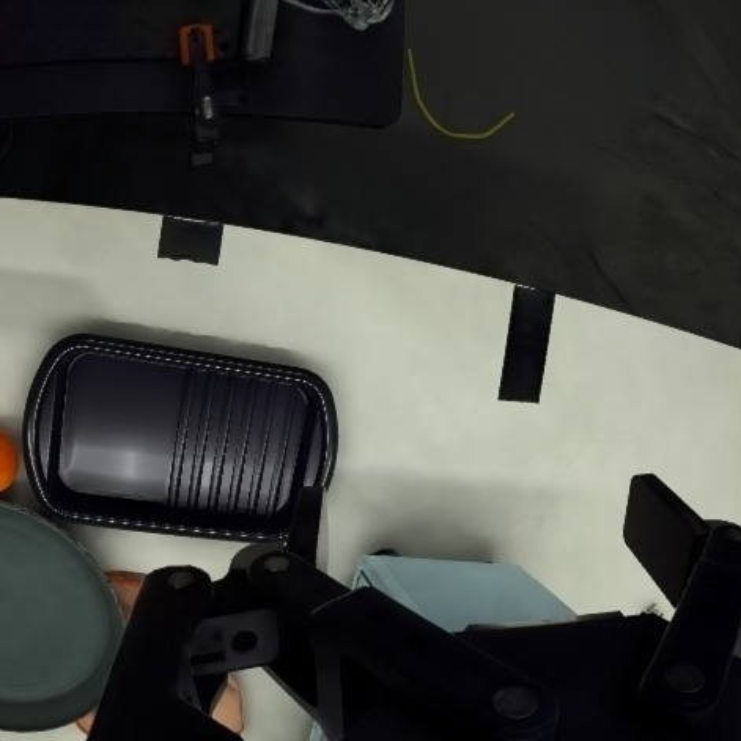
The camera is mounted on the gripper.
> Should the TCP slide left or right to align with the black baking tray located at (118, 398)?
left
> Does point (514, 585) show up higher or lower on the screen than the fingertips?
lower
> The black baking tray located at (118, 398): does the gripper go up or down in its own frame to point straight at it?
down
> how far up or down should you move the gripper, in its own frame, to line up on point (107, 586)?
down by 8.2 inches
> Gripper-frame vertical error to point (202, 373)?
down by 1.6 inches
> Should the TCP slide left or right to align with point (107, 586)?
left
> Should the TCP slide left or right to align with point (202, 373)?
left
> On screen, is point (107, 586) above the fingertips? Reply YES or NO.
NO
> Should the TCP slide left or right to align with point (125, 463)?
left
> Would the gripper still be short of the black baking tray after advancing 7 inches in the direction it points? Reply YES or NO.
YES
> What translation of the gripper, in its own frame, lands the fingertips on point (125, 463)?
left by 9.1 inches, then down by 4.3 inches, then forward by 11.0 inches
